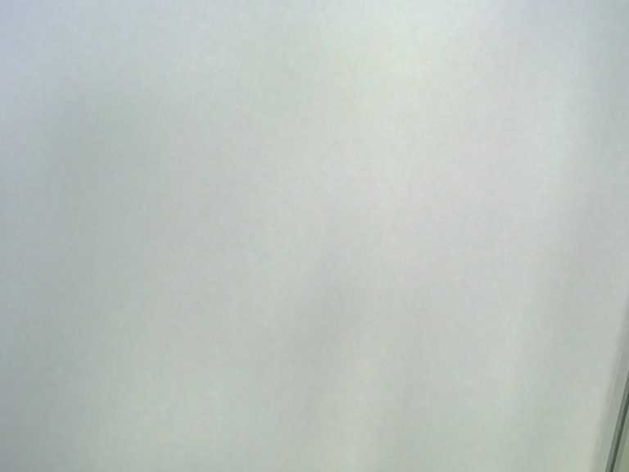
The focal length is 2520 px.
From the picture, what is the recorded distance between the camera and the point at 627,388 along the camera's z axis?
2.160 meters

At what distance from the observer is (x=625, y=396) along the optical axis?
2166 mm

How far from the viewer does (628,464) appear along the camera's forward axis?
2.191 meters

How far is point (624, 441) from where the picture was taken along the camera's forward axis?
2174mm

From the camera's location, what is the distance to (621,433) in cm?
219.8
